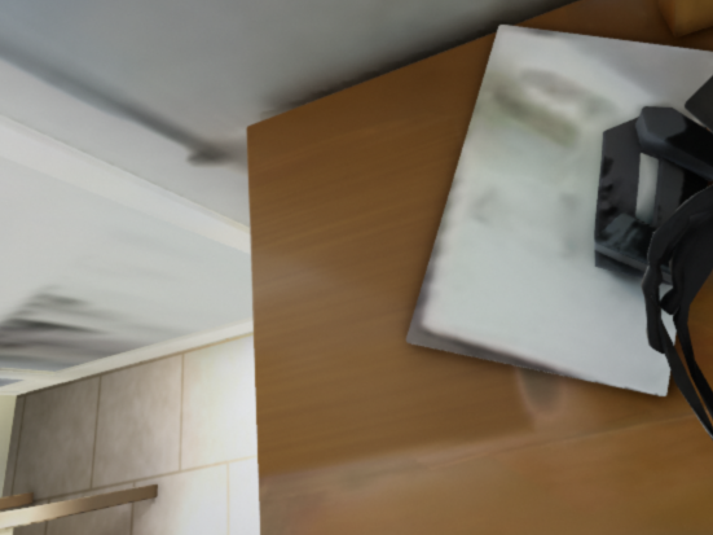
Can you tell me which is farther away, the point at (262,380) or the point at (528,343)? The point at (262,380).
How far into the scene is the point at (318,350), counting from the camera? About 597 mm.
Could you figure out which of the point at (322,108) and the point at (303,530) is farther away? The point at (322,108).
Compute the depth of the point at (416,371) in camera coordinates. About 543 mm.
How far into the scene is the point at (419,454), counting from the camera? About 525 mm.
